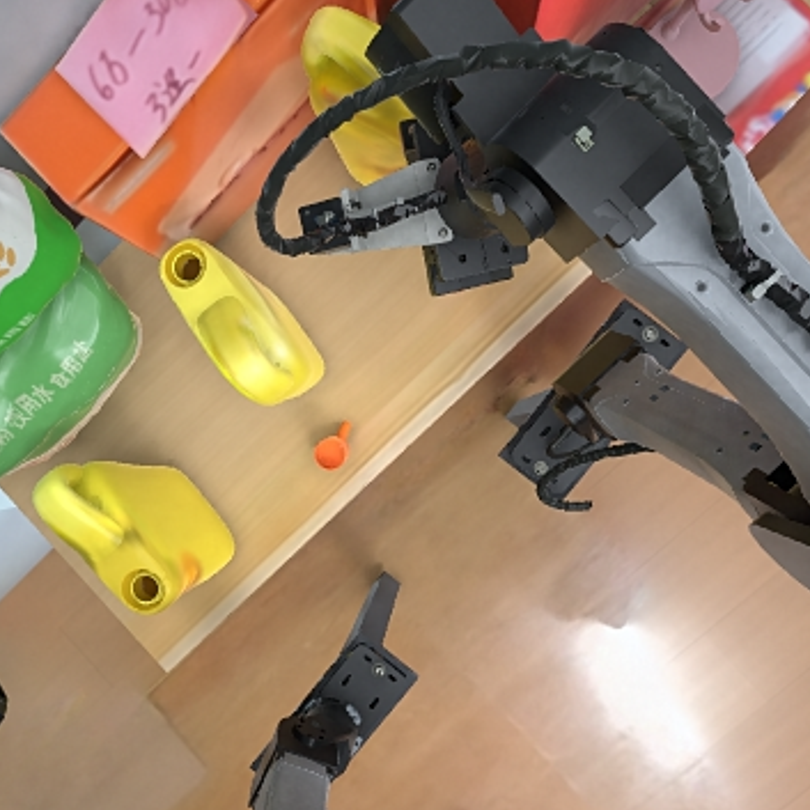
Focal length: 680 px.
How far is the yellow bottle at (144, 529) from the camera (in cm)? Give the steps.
True span ≈ 15.3 cm
Edge pixels: (83, 466), (197, 584)
Span in pixels = √((197 − 83)² + (584 − 466)²) = 164 px
Depth = focal length × true span ÷ span in pixels = 680 × 15.3 ÷ 164 = 63.4 cm
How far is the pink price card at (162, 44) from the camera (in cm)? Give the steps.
True span ≈ 9.3 cm
Edge pixels: (105, 0), (206, 79)
Span in pixels = √((206 − 105)² + (79 − 0)²) = 128 px
Depth = focal length × true span ÷ span in pixels = 680 × 9.3 ÷ 128 = 49.4 cm
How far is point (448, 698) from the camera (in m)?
1.470
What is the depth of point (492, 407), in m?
1.422
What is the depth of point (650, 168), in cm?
26.9
